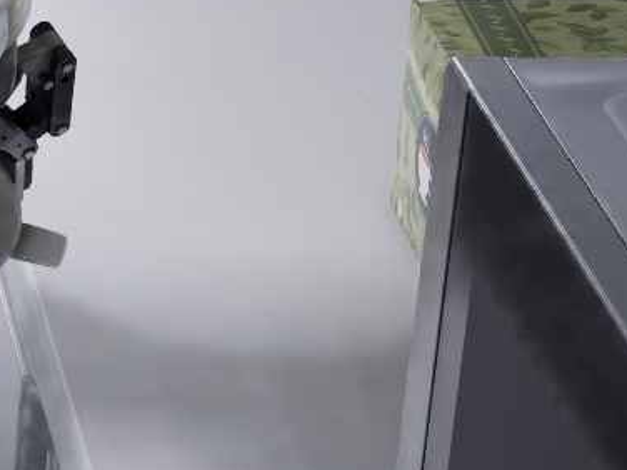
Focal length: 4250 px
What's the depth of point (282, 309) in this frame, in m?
2.19 m
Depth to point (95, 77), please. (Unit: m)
2.45 m
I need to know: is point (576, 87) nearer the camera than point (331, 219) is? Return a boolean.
true
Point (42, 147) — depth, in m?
2.35 m
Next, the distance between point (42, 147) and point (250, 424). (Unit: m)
0.34 m
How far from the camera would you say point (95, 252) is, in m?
2.23 m
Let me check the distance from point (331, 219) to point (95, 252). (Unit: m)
0.14 m
